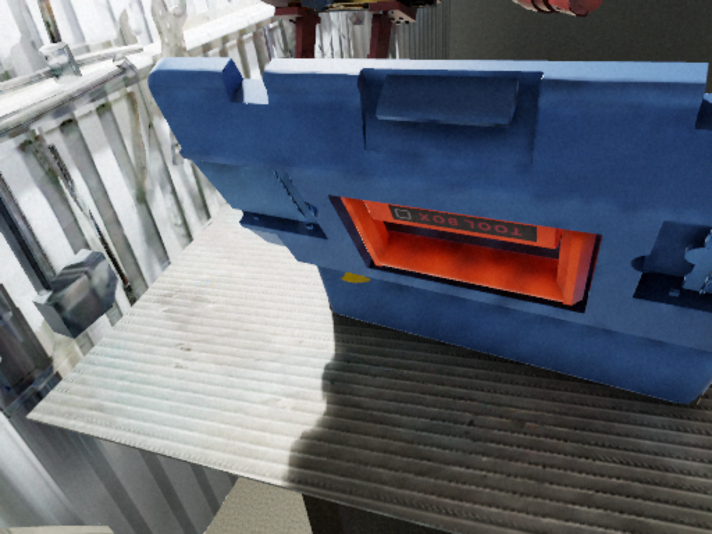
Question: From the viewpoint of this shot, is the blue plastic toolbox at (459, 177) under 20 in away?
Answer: Yes.

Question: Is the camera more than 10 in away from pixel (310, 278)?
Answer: Yes.

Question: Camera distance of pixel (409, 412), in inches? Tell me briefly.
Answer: Pixel (409, 412) lies at roughly 14.9 in from the camera.

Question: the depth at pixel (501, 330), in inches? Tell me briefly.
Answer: In camera coordinates, pixel (501, 330) has a depth of 15.4 in.

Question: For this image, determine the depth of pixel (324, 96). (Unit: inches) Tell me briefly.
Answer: From where the picture was taken, pixel (324, 96) is about 8.8 in away.

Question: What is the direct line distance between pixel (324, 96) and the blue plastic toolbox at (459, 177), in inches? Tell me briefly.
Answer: The distance separating pixel (324, 96) and the blue plastic toolbox at (459, 177) is roughly 2.8 in.

